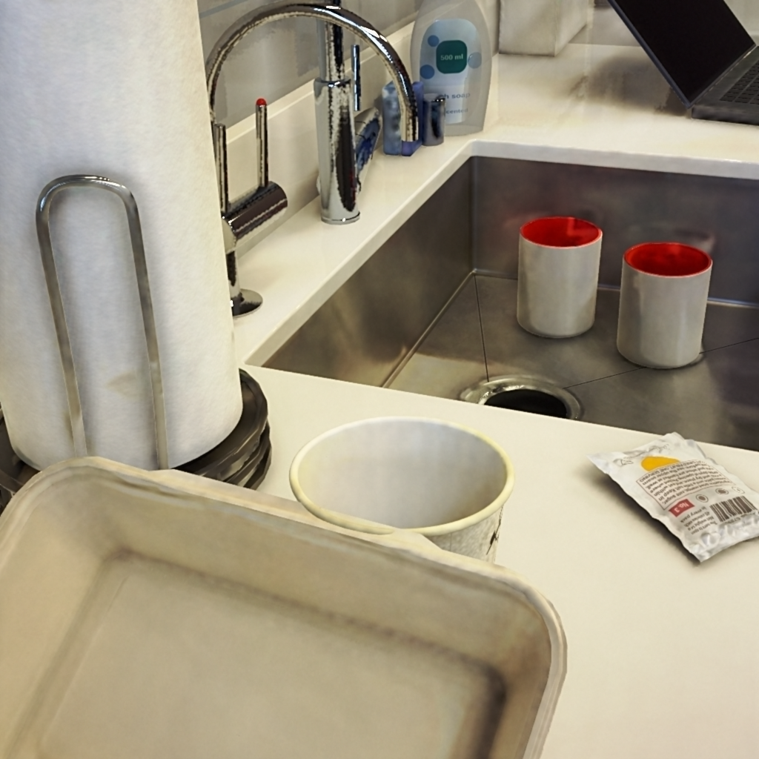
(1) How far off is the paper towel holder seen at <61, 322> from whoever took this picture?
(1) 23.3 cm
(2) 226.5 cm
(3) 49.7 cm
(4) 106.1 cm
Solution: 3
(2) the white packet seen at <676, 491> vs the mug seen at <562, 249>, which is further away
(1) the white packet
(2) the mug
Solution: 2
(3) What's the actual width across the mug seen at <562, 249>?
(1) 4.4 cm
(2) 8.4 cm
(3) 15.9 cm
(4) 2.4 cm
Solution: 2
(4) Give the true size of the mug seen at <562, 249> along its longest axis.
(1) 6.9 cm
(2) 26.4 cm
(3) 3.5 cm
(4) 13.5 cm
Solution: 4
